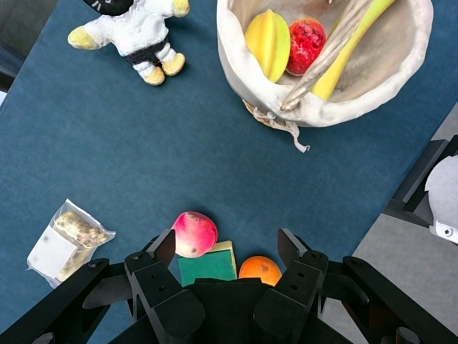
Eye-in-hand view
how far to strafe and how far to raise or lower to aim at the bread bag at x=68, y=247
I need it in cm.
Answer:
26.5 centimetres left and 7.7 centimetres down should do it.
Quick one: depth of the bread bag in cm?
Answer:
I'd estimate 27.6 centimetres.
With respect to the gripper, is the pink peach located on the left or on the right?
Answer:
Going by the photo, left.
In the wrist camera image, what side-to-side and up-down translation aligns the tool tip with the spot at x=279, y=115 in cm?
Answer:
Translate 5.9 centimetres right and 11.6 centimetres up.
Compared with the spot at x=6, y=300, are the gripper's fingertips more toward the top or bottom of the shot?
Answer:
The gripper's fingertips are nearer the top of the shot than the spot at x=6, y=300.
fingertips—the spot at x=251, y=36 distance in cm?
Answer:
Around 25.4 centimetres to the spot at x=251, y=36.
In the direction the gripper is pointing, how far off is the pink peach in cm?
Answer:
The pink peach is 9.2 centimetres ahead.
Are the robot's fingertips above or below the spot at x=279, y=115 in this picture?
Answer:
The robot's fingertips appear below the spot at x=279, y=115 in the picture.
